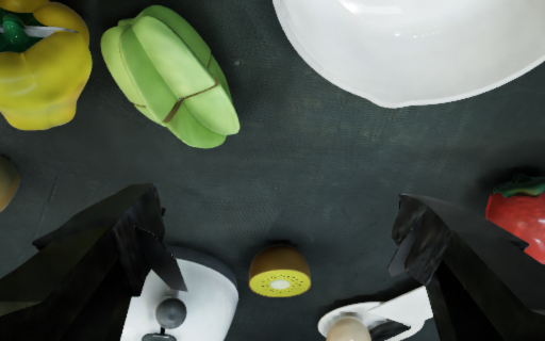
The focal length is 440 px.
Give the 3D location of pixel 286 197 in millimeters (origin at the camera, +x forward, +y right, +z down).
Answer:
(291, 9, 18)

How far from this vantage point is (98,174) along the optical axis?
0.894 feet

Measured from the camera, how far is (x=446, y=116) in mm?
236

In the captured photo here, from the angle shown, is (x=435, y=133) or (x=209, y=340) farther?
(x=209, y=340)

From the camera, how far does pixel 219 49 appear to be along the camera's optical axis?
0.671ft

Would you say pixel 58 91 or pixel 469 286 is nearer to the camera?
pixel 469 286

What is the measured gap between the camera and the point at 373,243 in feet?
1.097

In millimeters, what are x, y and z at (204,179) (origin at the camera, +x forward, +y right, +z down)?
(276, -42, 6)

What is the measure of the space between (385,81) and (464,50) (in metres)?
0.036

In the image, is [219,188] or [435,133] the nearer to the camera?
[435,133]

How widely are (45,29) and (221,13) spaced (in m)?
0.070

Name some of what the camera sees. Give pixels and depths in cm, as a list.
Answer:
- bell pepper (29,79): 16.0 cm
- kiwi (290,277): 31.6 cm
- green toy food (167,69): 17.6 cm

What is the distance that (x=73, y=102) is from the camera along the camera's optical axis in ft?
0.635

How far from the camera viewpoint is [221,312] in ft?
1.108

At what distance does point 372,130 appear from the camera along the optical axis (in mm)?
244

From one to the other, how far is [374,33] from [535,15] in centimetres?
6.2

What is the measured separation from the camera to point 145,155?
0.851 ft

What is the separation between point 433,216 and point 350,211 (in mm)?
193
